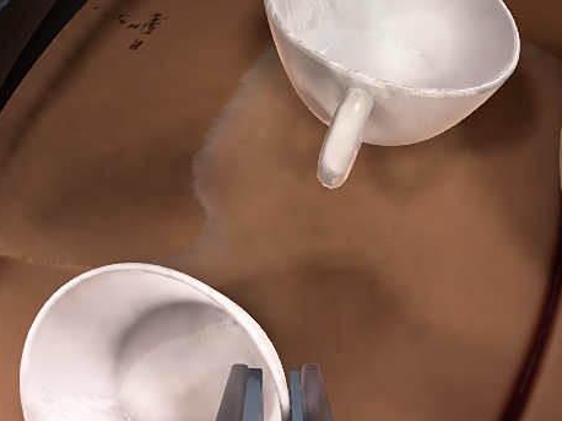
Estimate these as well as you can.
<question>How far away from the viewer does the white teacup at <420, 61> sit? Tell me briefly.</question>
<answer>Maybe 0.144m.</answer>
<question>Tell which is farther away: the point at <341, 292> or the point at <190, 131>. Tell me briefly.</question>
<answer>Farther: the point at <190, 131></answer>
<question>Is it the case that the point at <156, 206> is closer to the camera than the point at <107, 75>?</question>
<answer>Yes</answer>
